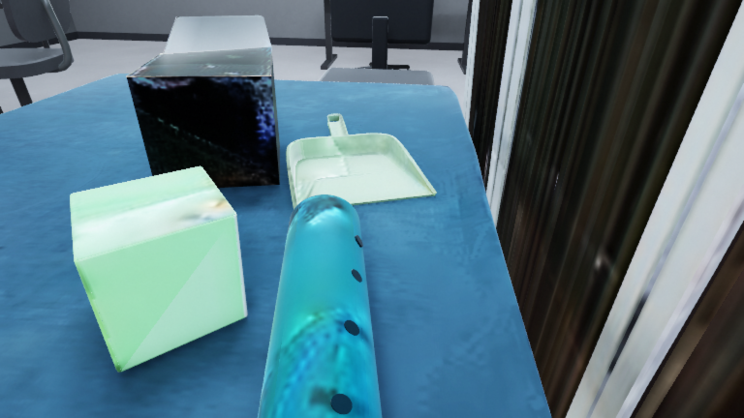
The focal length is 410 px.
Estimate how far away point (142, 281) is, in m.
0.19
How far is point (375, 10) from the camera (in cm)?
157.6
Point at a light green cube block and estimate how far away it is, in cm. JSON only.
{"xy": [149, 286], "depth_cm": 19.0}
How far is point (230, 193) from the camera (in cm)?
36.2
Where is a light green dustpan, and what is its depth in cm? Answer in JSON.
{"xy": [388, 176], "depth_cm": 38.9}
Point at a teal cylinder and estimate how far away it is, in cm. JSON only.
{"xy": [314, 372], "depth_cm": 14.9}
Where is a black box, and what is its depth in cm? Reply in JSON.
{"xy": [218, 93], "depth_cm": 32.5}
